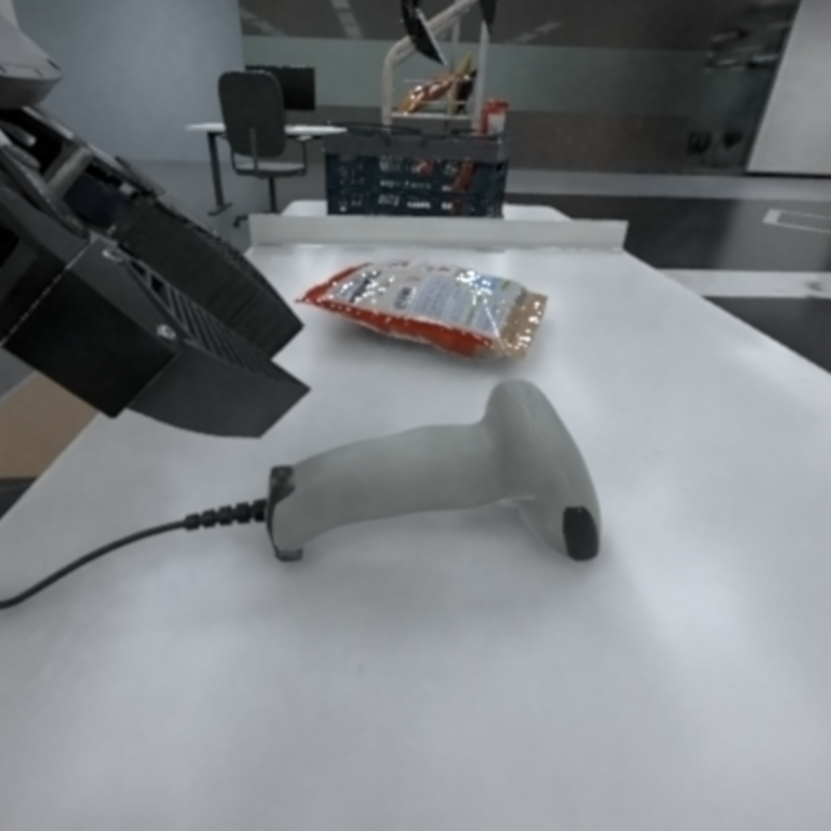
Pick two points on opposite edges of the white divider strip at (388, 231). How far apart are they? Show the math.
Physical span: about 59.8 cm
Edge pixels: (250, 230), (623, 235)
Span in the image = sqrt((623 - 250)^2 + (235 - 230)^2) = 373 px
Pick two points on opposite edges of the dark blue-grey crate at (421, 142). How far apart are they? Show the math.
Physical span: about 33.0 cm
Edge pixels: (324, 167), (507, 174)
Span in the image = sqrt((507 - 324)^2 + (174 - 167)^2) = 183 px
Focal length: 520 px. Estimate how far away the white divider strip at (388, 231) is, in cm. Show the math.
Distance = focal length * physical span / span in the image = 520 * 59.8 / 373 = 83.4 cm
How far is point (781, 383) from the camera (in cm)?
44.1
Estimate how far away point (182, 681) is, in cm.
20.0
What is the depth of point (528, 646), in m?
0.218
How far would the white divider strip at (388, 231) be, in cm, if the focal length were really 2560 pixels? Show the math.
Distance = focal length * physical span / span in the image = 2560 * 59.8 / 373 = 410.4 cm
